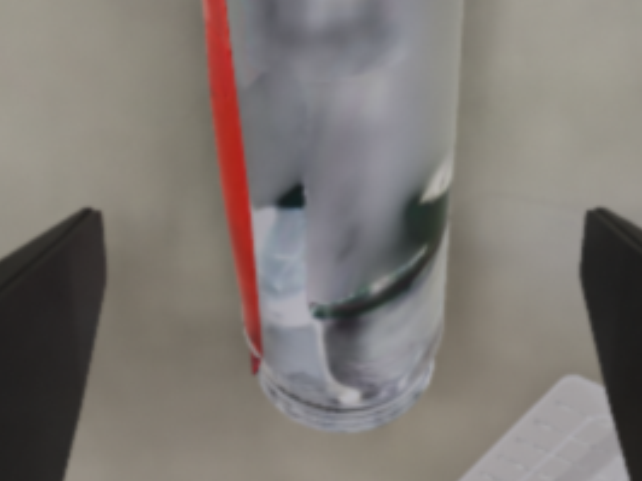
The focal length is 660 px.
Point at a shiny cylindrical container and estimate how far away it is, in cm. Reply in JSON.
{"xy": [317, 6], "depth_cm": 10.3}
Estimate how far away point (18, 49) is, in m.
0.167
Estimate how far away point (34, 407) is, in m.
0.079
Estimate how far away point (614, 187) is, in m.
0.168
